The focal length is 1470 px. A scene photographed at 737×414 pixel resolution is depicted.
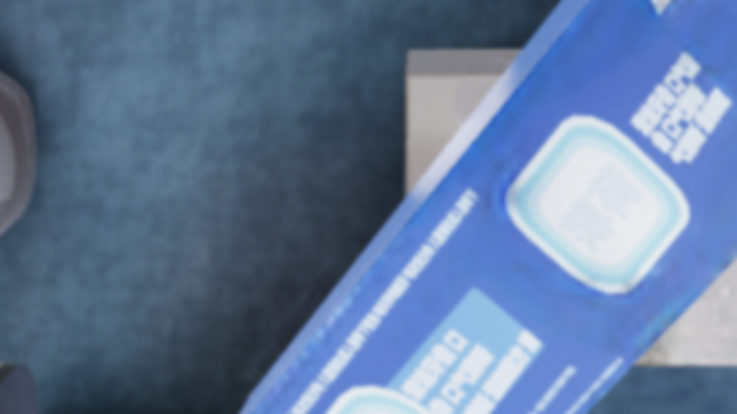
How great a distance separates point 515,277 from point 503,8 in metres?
0.120

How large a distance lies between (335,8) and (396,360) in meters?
0.130

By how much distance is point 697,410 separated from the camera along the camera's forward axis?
0.464 metres

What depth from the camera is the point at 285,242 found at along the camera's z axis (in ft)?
1.499

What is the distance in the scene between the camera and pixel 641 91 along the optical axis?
329 mm

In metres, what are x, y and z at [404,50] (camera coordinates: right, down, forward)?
(0.011, -0.047, 0.442)

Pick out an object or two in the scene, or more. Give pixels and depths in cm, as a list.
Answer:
- blue toothpaste box (517, 330): 34.9 cm

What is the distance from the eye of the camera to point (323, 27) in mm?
442

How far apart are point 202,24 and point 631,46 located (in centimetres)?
16.0

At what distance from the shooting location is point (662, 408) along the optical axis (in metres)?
0.464

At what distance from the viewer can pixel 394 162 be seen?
0.450 meters

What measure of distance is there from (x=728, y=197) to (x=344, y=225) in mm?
152

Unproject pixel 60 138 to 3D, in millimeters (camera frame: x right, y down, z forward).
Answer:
(-92, -21, 452)

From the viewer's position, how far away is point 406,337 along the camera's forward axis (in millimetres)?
353

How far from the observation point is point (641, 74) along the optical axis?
0.328m
